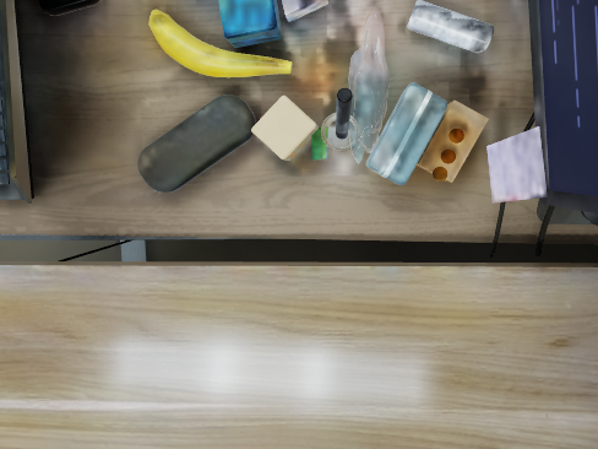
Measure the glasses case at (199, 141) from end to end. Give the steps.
True size ≈ 15.5 cm
Edge pixels: (144, 180), (249, 107)
Size in pixels = sqrt((249 - 144)^2 + (180 - 107)^2) = 128 px
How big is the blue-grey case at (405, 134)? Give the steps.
True size ≈ 10.4 cm
Edge pixels: (383, 176), (429, 90)
Size in pixels = sqrt((429 - 383)^2 + (176 - 90)^2) = 98 px
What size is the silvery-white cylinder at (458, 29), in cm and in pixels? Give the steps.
True size ≈ 9.4 cm
Edge pixels: (412, 13), (490, 40)
Size in pixels = sqrt((490 - 412)^2 + (40 - 13)^2) = 83 px
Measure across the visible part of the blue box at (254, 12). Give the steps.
True size ≈ 6.9 cm
Edge pixels: (221, 19), (278, 8)
Size in pixels = sqrt((278 - 221)^2 + (19 - 8)^2) = 58 px
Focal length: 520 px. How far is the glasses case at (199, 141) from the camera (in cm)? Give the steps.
Distance = focal length * true size / size in pixels = 520 * 15.5 / 128 = 63.0 cm
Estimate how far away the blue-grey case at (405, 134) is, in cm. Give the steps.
Distance = focal length * true size / size in pixels = 520 * 10.4 / 98 = 55.2 cm
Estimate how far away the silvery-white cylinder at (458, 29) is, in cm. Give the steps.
Distance = focal length * true size / size in pixels = 520 * 9.4 / 83 = 58.9 cm
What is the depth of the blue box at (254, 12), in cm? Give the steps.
Distance = focal length * true size / size in pixels = 520 * 6.9 / 58 = 61.9 cm
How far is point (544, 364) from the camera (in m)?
0.589
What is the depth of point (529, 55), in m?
0.618
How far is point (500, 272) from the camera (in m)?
0.582
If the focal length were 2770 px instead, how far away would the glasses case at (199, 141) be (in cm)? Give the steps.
Distance = focal length * true size / size in pixels = 2770 * 15.5 / 128 = 335.4 cm
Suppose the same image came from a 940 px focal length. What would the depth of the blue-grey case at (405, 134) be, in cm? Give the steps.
Distance = focal length * true size / size in pixels = 940 * 10.4 / 98 = 99.8 cm
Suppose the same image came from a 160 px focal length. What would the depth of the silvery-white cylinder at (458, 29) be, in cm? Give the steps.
Distance = focal length * true size / size in pixels = 160 * 9.4 / 83 = 18.1 cm
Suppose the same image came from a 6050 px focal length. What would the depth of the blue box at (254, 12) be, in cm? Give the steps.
Distance = focal length * true size / size in pixels = 6050 * 6.9 / 58 = 719.7 cm
